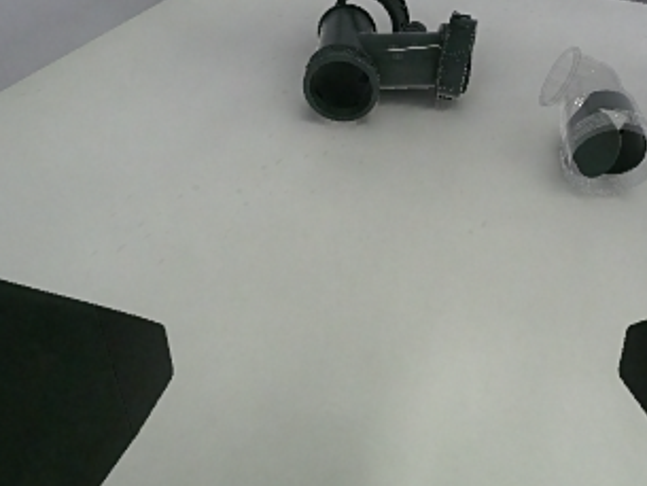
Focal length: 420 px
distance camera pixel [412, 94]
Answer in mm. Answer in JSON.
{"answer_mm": 344}
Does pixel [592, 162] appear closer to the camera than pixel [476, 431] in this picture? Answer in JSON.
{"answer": false}
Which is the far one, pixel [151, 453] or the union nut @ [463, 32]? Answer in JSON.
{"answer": "union nut @ [463, 32]"}
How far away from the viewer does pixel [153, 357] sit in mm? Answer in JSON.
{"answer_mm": 82}
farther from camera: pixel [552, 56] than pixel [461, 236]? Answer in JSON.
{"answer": true}
